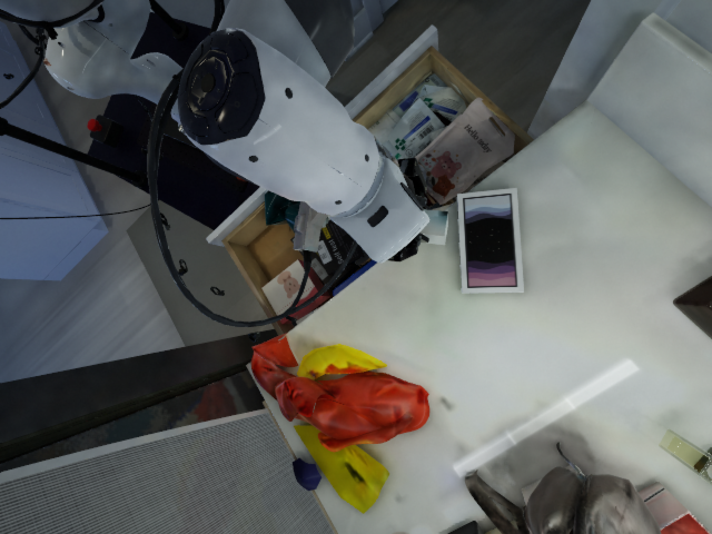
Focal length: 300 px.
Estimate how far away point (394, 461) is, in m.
0.56
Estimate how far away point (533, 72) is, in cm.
141.9
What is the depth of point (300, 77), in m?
0.19
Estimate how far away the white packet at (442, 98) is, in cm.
70.3
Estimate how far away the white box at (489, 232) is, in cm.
51.8
